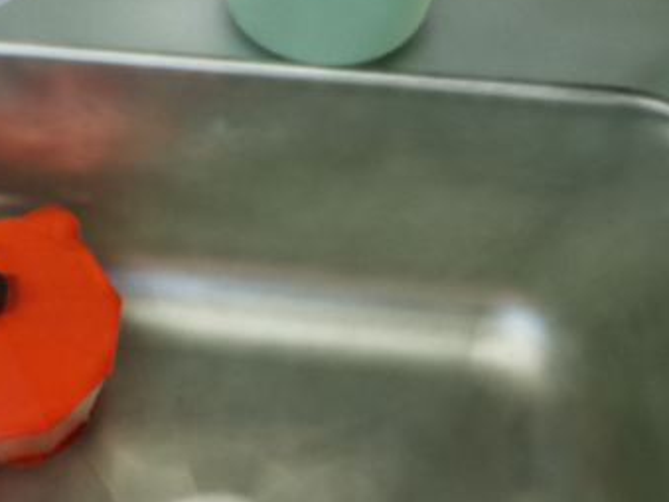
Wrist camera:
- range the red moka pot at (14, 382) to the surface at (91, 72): 126 millimetres
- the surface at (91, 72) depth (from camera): 301 millimetres
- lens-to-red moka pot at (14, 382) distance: 304 millimetres
